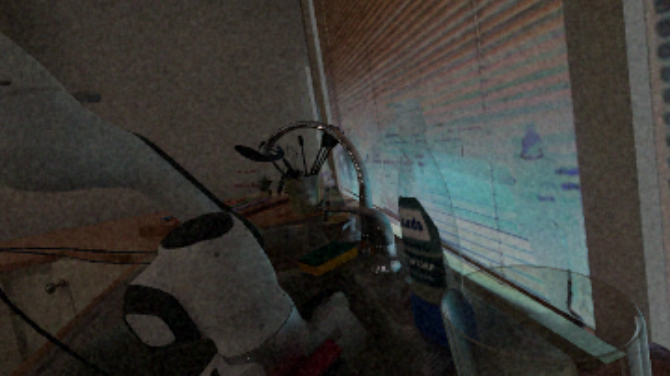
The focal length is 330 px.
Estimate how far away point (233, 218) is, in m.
0.347
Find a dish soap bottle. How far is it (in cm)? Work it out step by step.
Position in the image: (434, 276)
Opposite edges: (400, 226), (455, 219)
Size in pixels = √((455 - 400)² + (226 - 219)²) = 55 px
True size ≈ 6.0 cm
Depth = focal length × true size / size in pixels = 330 × 6.0 / 55 = 36.0 cm
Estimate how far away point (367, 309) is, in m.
0.495
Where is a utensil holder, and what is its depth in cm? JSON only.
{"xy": [302, 200], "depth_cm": 111.8}
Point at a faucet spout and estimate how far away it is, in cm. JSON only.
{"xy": [348, 144], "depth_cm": 64.3}
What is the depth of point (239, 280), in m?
0.320
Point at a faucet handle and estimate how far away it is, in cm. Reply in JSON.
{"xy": [378, 235], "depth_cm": 53.5}
